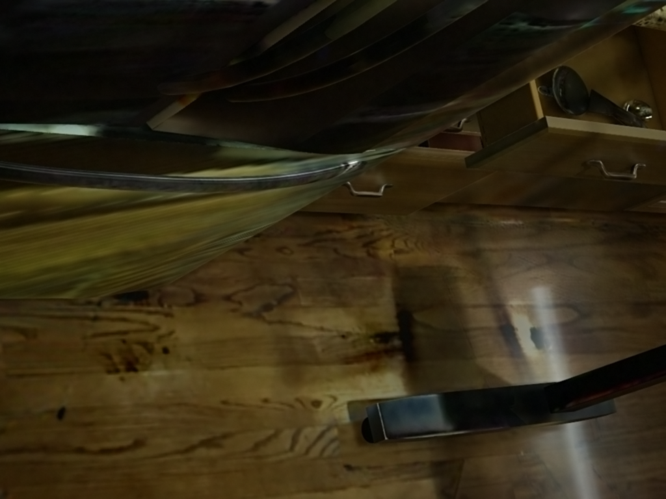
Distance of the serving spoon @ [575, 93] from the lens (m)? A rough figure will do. The serving spoon @ [575, 93] sits 2.2 m from the camera.
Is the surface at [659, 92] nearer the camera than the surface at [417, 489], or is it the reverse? Between the surface at [659, 92] and the surface at [417, 489], the one that comes first in depth is the surface at [659, 92].
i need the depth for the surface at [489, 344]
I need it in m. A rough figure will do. The depth of the surface at [489, 344] is 3.0 m.
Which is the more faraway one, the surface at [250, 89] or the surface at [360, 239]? Given the surface at [250, 89] and the surface at [360, 239], the farther one from the lens is the surface at [360, 239].
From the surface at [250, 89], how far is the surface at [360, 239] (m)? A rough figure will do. The surface at [250, 89] and the surface at [360, 239] sit about 1.3 m from each other.
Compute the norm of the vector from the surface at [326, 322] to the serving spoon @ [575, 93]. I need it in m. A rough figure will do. distance from the surface at [326, 322] to the serving spoon @ [575, 93] is roughly 0.8 m
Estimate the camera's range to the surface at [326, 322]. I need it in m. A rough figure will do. The scene depth at the surface at [326, 322] is 2.7 m.
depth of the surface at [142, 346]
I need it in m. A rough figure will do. Looking through the camera, the surface at [142, 346] is about 2.5 m away.
